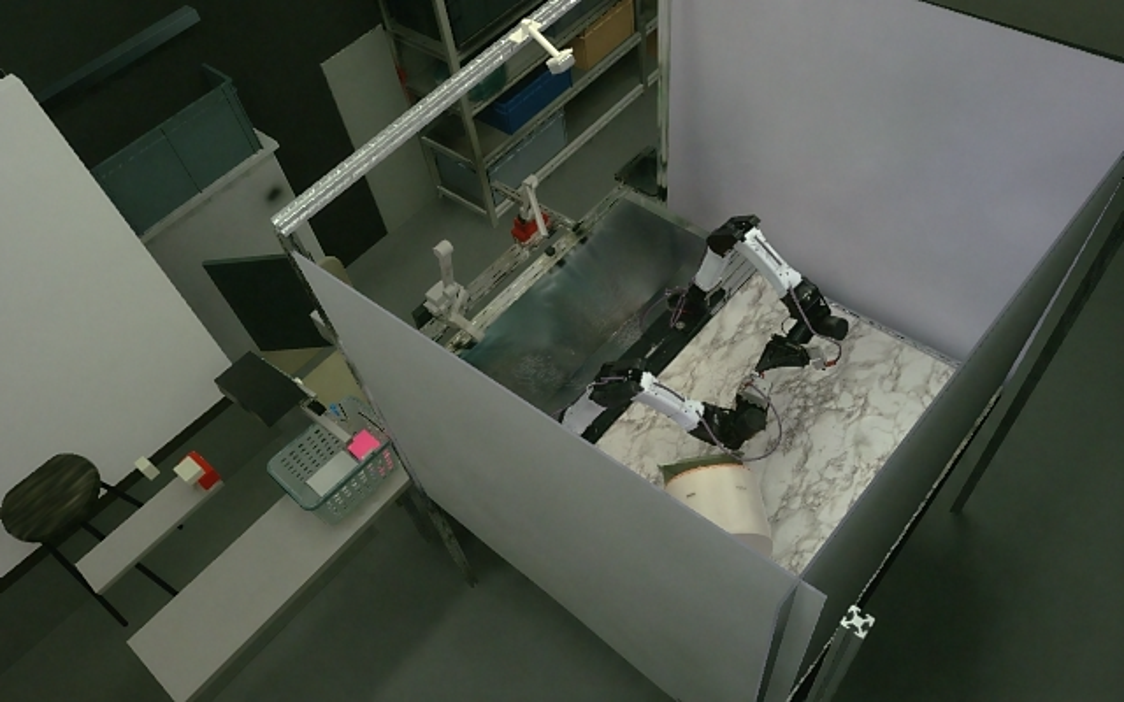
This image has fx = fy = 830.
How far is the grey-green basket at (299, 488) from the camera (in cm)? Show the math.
Actual size ≈ 24.4 cm
Opposite edges: (308, 428), (368, 496)
Apparent size = √((368 − 308)² + (496 − 428)²) = 91 px
Distance from the camera = focal length × actual size ÷ apparent size = 830 × 24.4 ÷ 91 = 222.5 cm
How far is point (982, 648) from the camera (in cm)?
258.2
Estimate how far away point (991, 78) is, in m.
1.761
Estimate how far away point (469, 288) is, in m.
2.655
